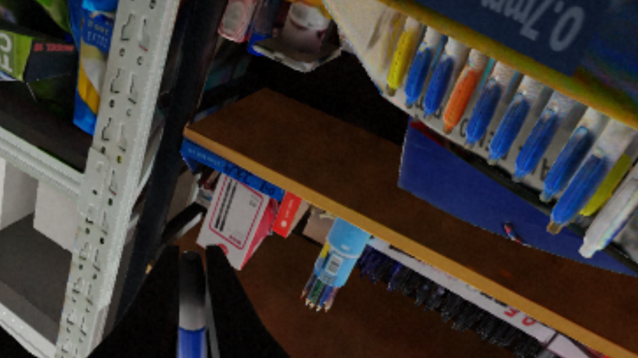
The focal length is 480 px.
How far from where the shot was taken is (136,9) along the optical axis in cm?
53.7

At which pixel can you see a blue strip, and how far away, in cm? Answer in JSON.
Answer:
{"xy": [194, 151], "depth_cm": 67.3}

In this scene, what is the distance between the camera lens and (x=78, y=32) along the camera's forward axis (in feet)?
1.949

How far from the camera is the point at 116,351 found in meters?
0.064

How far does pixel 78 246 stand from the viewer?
711 mm

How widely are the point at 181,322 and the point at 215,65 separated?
0.705m

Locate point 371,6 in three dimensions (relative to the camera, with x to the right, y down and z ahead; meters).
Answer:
(0.028, -0.107, 0.302)

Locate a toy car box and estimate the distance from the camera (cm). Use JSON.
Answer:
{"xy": [23, 46], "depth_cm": 55.8}

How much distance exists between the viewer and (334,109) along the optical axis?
92.1 cm

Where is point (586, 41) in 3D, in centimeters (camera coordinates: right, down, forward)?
(7.3, -4.1, 15.9)

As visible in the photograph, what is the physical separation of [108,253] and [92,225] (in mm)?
50

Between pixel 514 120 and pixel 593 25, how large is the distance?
5.12 inches

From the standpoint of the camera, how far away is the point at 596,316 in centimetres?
64.7

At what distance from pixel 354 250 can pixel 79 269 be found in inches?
17.10

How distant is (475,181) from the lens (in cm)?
45.4

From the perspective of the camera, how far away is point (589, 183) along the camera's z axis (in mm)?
246
